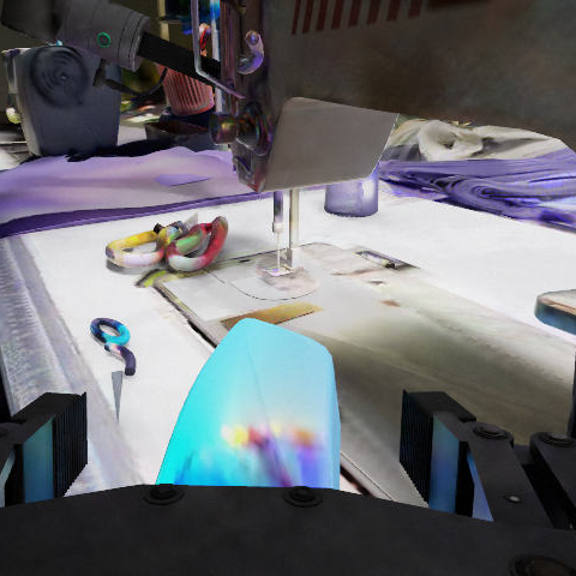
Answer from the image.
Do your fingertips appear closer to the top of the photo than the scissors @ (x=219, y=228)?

No.

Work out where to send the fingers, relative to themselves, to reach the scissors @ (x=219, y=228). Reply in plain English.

Travel 3.0 cm to the left, 4.7 cm up and 34.1 cm forward.

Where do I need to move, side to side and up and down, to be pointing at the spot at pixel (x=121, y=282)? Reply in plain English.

Go 10.3 cm to the left and 0.4 cm up.

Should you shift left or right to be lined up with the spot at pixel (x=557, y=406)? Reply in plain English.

Right, I think.

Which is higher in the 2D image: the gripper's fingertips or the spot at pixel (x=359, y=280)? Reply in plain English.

The spot at pixel (x=359, y=280) is higher in the 2D image.

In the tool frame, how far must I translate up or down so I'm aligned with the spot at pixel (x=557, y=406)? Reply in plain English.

The up/down offset of the spot at pixel (x=557, y=406) from the tool axis, in the gripper's frame, is 3.9 cm down.

